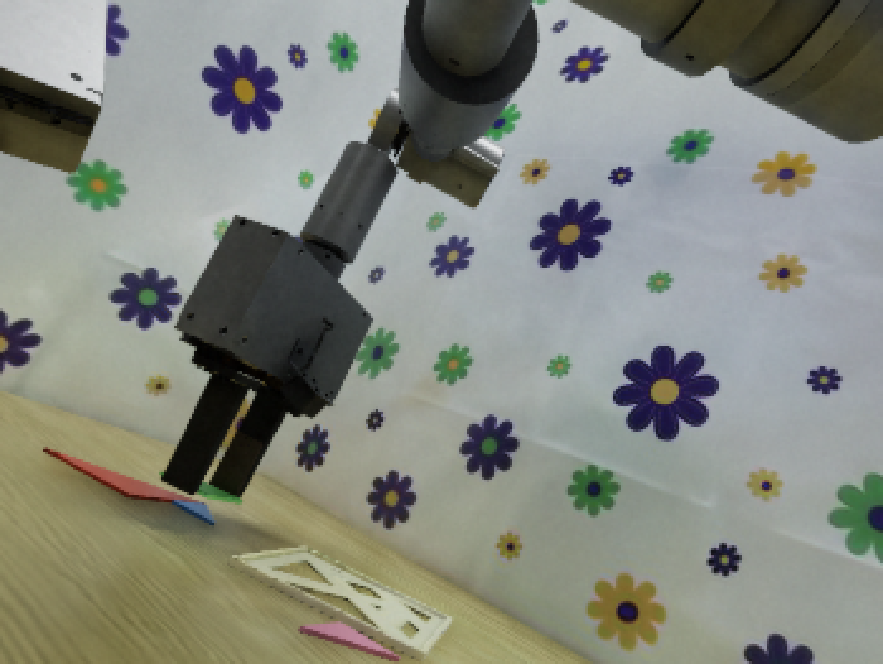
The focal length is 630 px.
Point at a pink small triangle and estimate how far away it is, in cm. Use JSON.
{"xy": [339, 629], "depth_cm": 33.7}
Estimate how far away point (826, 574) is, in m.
0.523
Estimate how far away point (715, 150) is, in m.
0.709
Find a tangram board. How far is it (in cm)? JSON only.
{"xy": [389, 607], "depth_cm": 44.0}
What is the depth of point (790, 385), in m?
0.581
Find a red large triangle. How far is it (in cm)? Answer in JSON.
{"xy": [129, 488], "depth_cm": 44.2}
